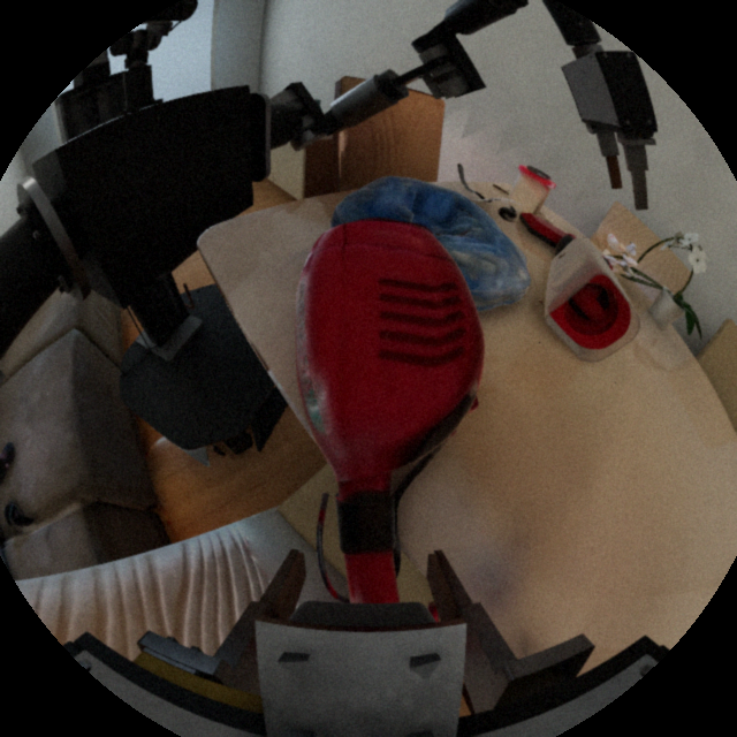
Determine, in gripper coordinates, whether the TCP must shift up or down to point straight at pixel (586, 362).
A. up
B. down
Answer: A
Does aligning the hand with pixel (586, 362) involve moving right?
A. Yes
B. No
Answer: A
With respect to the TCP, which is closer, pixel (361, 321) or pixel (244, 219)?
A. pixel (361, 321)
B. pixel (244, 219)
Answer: A
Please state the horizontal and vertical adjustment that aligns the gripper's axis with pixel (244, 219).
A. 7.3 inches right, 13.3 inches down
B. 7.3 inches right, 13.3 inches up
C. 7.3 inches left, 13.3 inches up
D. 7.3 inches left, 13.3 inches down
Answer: C
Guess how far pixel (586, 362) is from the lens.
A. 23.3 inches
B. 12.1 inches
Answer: B
